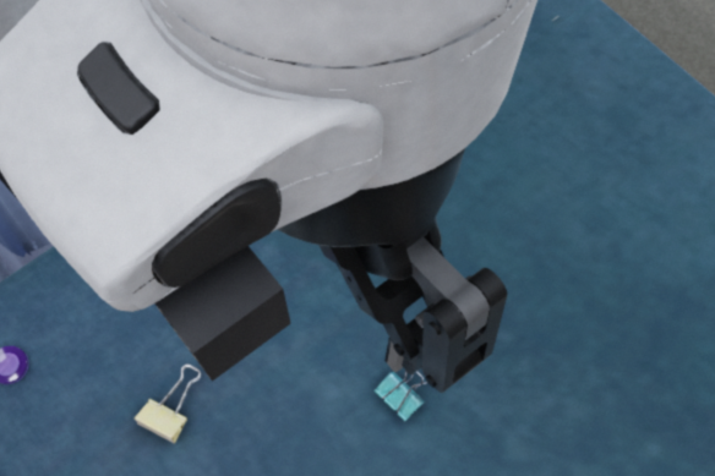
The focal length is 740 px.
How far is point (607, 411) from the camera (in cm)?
54.5
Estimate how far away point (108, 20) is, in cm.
15.4
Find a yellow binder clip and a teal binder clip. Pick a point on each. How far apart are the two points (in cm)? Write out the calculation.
Yellow binder clip: at (151, 416), depth ≈ 53.8 cm
Teal binder clip: at (396, 395), depth ≈ 54.1 cm
Offset across the image ≈ 17.9 cm
Depth offset = 54.1 − 53.8 = 0.3 cm
Straight-line distance = √(offset across the image² + depth offset²) = √(17.9² + 0.3²) = 17.9 cm
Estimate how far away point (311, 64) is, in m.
0.132
